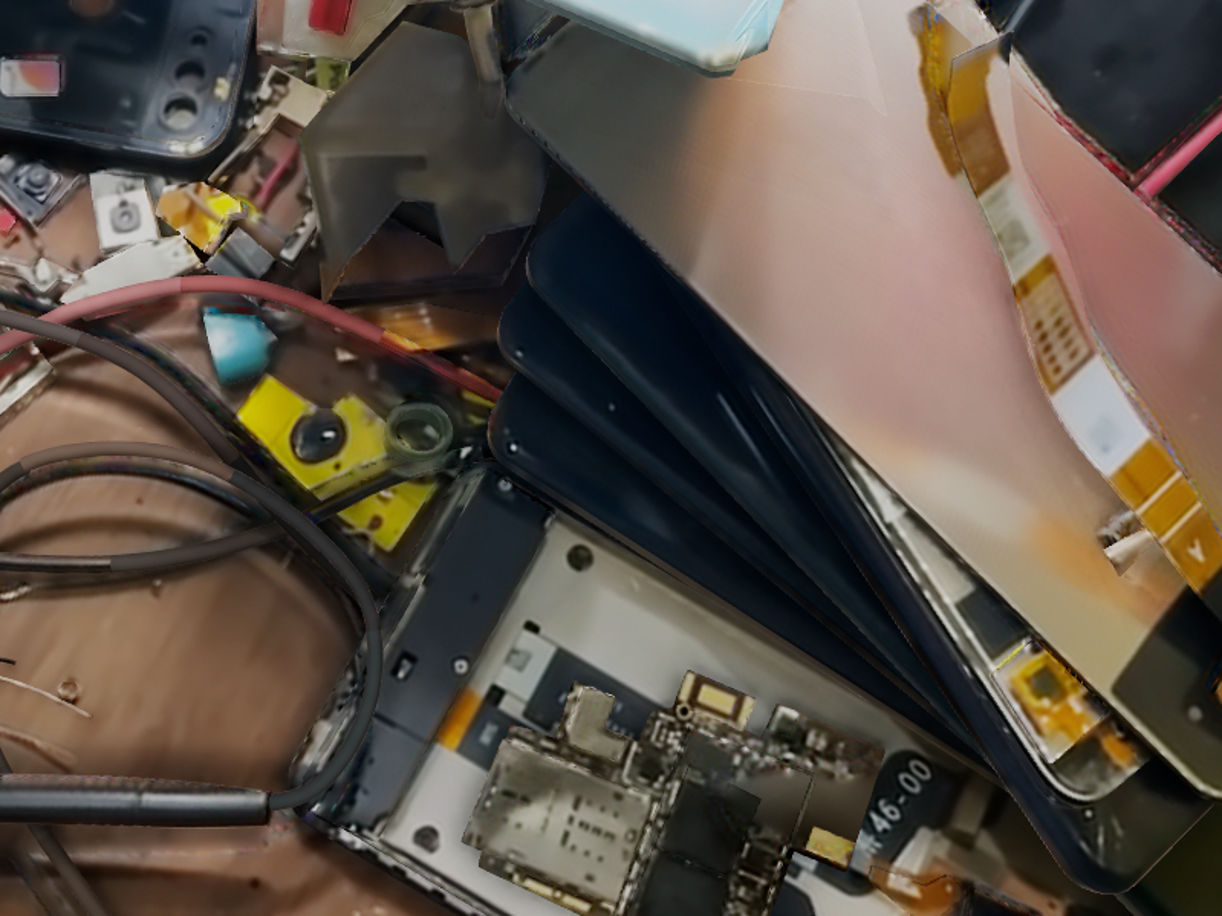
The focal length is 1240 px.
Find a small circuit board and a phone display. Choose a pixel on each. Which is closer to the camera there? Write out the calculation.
Small circuit board: pixel (621, 847), depth: about 22.5 cm
Phone display: pixel (1080, 390), depth: about 19.3 cm
Depths: 19.3 < 22.5
Closer: phone display
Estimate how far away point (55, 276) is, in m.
0.258
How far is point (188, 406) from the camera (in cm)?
24.2
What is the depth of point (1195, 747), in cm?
19.3
